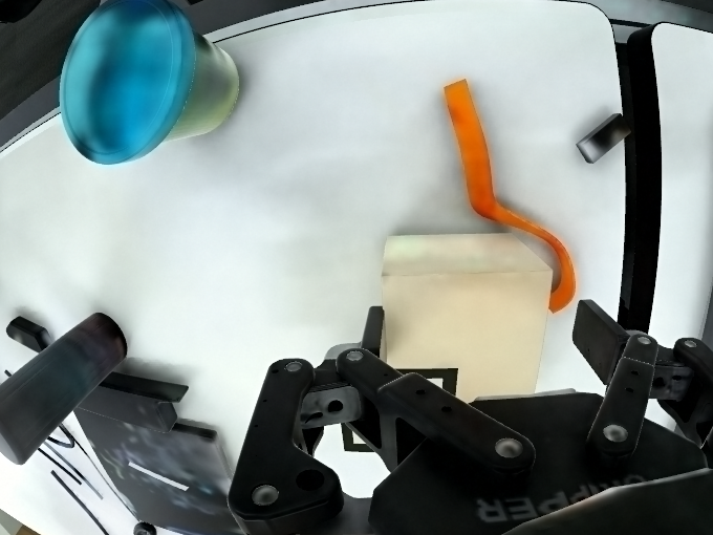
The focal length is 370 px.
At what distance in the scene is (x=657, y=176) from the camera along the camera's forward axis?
0.531 ft

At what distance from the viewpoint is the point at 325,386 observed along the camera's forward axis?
0.11 m

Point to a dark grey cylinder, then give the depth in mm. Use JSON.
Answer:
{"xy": [70, 373], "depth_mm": 187}

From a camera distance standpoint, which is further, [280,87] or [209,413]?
[209,413]

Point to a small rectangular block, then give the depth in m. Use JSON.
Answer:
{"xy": [614, 126], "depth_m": 0.155}

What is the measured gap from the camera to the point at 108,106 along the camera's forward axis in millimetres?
117

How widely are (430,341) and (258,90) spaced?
155mm

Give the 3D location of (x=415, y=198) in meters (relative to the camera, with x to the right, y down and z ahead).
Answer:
(0.031, -0.036, 0.192)

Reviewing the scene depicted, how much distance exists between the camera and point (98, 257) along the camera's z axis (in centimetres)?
22.9

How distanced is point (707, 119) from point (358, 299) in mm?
250

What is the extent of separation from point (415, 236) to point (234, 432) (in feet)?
0.68

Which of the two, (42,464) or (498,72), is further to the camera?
(42,464)

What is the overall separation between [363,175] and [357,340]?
0.322 ft

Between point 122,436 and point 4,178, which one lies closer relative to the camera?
point 4,178

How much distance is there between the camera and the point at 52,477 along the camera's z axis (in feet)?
1.24

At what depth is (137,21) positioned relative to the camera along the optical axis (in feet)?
0.34

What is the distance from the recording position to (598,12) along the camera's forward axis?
0.14 meters

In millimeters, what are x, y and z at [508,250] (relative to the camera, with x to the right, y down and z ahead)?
(70, -8, 162)

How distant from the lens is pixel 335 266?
210 mm
